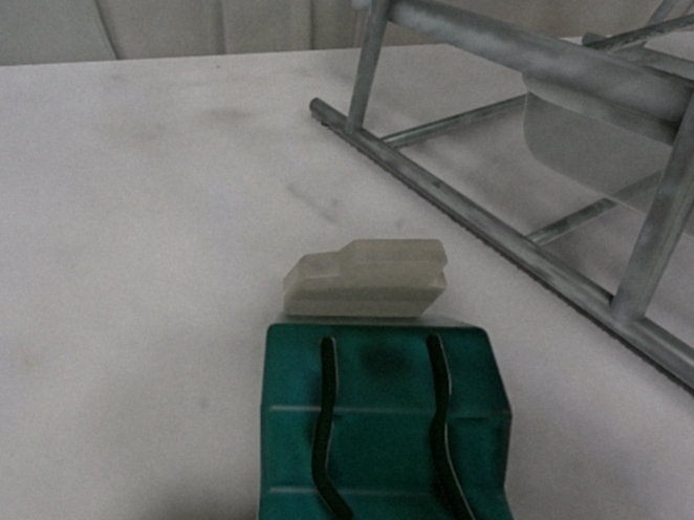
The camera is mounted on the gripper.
Q: In this image, is the silver mesh rack at [629, 111] over 8.6 cm away from the camera?
A. No
B. Yes
A: B
Q: distance from camera to the surface at [230, 111]?
A. 25.4 cm
B. 12.3 cm
A: A
Q: If I'm looking through this camera, how far away is the surface at [598, 207]?
A. 12.9 cm
B. 26.5 cm
C. 37.9 cm
D. 18.5 cm
A: D
